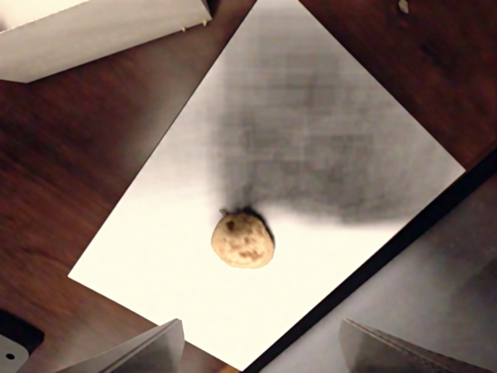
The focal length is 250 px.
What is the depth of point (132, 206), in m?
0.153
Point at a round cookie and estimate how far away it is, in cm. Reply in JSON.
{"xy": [234, 247], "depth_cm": 15.3}
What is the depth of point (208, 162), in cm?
14.5
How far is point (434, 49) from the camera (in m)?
0.129
